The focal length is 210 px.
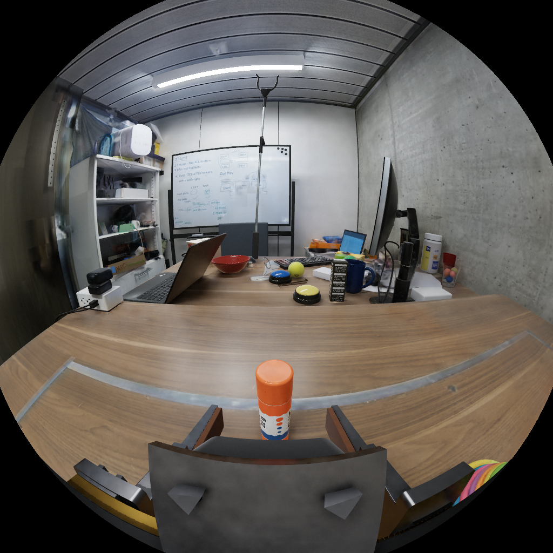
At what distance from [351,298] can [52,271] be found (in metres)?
1.95

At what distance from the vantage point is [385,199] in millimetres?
628

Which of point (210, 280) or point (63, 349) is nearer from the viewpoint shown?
point (63, 349)

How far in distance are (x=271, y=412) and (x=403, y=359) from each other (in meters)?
0.25

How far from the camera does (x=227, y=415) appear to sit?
0.627ft

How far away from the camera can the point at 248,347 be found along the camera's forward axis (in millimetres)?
319

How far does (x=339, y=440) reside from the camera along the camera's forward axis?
7.1 cm

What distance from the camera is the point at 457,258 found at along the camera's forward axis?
0.75 metres

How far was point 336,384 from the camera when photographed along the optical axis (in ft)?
0.78

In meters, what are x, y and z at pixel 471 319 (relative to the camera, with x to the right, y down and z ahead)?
(0.488, 0.109, 0.339)

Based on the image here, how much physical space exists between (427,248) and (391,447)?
105.7cm

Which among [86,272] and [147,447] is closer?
[147,447]

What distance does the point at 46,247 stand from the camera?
2.654 feet

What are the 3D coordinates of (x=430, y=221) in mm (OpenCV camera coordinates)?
(908, -326, 941)

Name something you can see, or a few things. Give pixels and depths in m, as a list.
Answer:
- black charger (92, 279): 0.366 m
- laptop (188, 272): 0.611 m
- dark blue mug (357, 273): 0.629 m
- orange glue stick (271, 424): 0.138 m
- keyboard (319, 260): 1.033 m
- computer monitor (384, 226): 0.698 m

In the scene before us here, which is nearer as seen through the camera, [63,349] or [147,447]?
[147,447]

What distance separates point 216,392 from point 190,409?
0.138 feet

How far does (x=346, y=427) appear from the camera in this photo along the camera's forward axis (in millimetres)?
77
